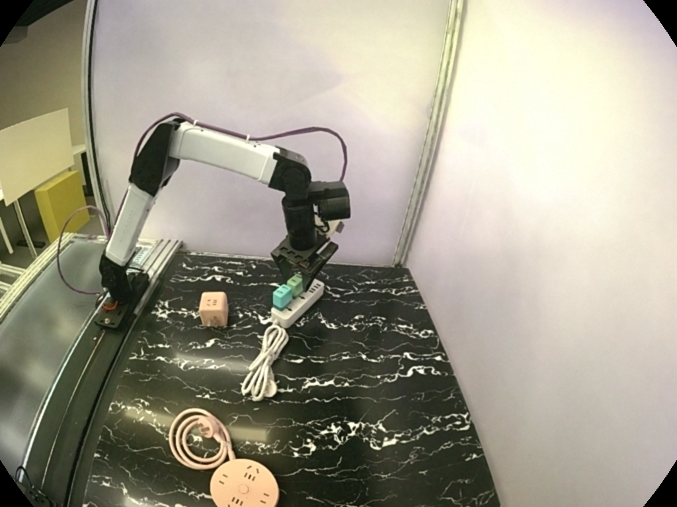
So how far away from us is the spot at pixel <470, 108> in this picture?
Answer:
I'd estimate 20.6 in.
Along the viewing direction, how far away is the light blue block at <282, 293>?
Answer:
Looks like 22.3 in.
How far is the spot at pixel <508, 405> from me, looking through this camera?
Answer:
Estimated at 14.3 in.
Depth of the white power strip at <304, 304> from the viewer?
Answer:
Around 24.2 in.
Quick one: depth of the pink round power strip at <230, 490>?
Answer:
Depth: 10.3 in.
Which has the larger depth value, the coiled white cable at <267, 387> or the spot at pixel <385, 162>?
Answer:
The spot at pixel <385, 162> lies farther out.
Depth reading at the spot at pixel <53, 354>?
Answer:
13.7 in or so.
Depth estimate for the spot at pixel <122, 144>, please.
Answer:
Looks like 23.7 in.
